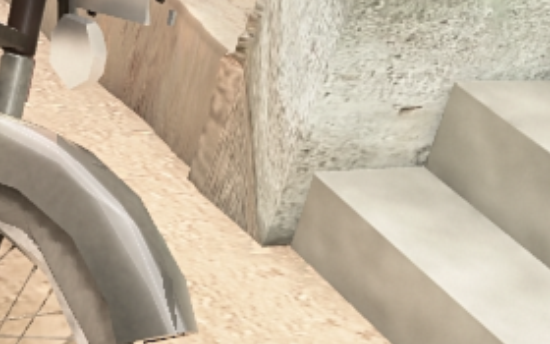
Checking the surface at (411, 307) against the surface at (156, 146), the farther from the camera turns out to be the surface at (156, 146).
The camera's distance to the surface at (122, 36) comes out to 3.34 metres.
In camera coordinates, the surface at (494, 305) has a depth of 2.54 metres.
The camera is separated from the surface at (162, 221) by 2.84 metres.
